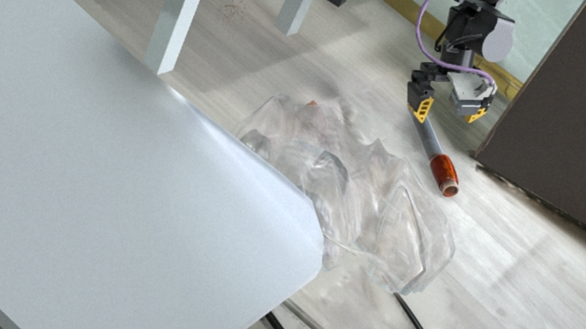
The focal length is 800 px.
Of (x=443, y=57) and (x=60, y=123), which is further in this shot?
(x=443, y=57)

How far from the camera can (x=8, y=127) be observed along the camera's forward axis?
75.1 centimetres

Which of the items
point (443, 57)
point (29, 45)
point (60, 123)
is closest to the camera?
point (60, 123)

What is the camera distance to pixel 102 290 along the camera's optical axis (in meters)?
0.658

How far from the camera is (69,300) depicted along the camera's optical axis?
2.096 feet

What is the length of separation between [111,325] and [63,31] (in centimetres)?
38.9

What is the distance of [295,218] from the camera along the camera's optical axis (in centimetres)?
81.3

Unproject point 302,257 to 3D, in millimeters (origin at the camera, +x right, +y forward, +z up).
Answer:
(10, 775, -90)

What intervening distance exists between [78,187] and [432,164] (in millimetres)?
797

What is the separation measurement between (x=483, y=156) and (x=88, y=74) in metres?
0.833

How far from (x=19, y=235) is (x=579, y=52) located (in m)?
0.974

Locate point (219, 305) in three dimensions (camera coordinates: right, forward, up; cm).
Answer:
(-6.2, 69.3, -12.0)

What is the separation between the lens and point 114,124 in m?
0.812

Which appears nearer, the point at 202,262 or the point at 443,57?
the point at 202,262

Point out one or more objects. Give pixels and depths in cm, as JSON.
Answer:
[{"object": "grey pipe", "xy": [446, 176], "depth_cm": 136.4}]

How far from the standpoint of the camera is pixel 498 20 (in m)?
1.202

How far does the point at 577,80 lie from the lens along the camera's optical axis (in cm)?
132.7

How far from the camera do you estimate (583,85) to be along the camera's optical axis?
4.362ft
